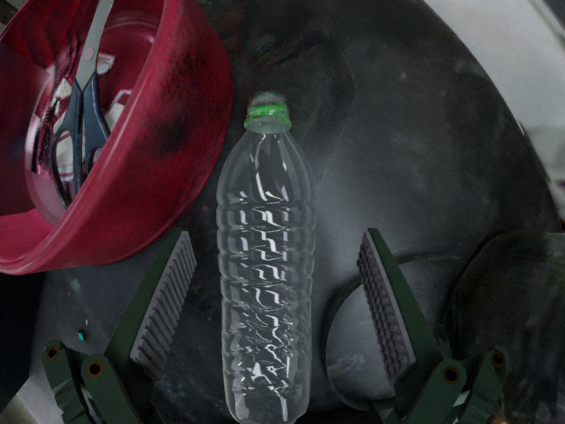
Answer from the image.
> Give me the range from the camera to the point at 393,404. Don't use digits.
One hundred seventy-eight millimetres.
> What's the distance from my viewpoint to the clear plastic bottle at 277,201? Don't use digits.
One hundred thirty-five millimetres.
> Report the point-to-point distance between the blue handled scissors at 99,133 and the clear plastic bottle at 277,201. Don't use digits.
One hundred thirty-two millimetres.
> Can you tell me which is farther away, the point at 516,189 or the blue handled scissors at 99,133?
The point at 516,189.
> What is the distance between the camera and the point at 219,26? Don't use digits.
One hundred ninety-seven millimetres.
> Is the point at 93,171 at a shallower depth than the point at 344,297? (Y/N)
Y.
> Estimate the camera's range to the point at 516,272. Don't use digits.
One hundred twenty-six millimetres.
> How far is the point at 93,171 to the point at 516,189? Don't use digits.
Three hundred thirty-five millimetres.
